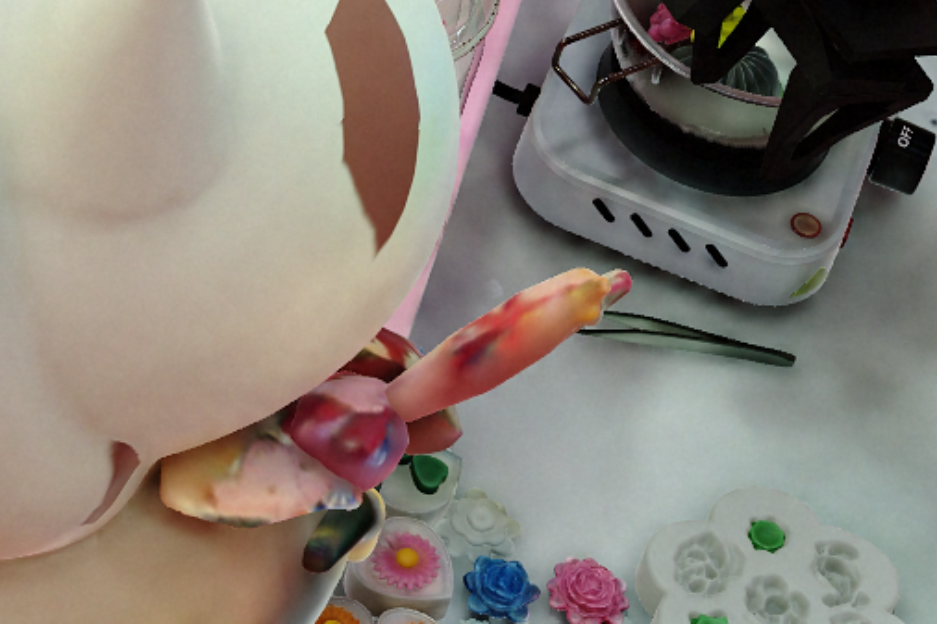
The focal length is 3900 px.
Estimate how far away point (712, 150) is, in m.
1.785
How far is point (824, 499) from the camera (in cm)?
175.4
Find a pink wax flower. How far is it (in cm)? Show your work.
Location: (574, 595)
Edge pixels: (549, 590), (625, 590)
Apparent size = 625 - 549 = 76 px
Actual size: about 3.4 cm
Distance from the camera = focal length * actual size / apparent size = 3900 * 3.4 / 76 = 174.5 cm
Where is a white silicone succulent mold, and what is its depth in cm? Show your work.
Location: (843, 563)
Edge pixels: (642, 554), (885, 554)
Apparent size = 885 - 642 = 243 px
Actual size: about 11.1 cm
Distance from the camera = focal length * actual size / apparent size = 3900 * 11.1 / 243 = 178.1 cm
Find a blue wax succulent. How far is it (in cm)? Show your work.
Location: (512, 584)
Edge pixels: (463, 578), (538, 597)
Apparent size = sqrt((538 - 463)^2 + (597 - 578)^2) = 77 px
Actual size: about 3.4 cm
Distance from the camera = focal length * actual size / apparent size = 3900 * 3.4 / 77 = 172.2 cm
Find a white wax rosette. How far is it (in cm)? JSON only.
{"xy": [489, 523], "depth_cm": 169.0}
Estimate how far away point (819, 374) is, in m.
1.801
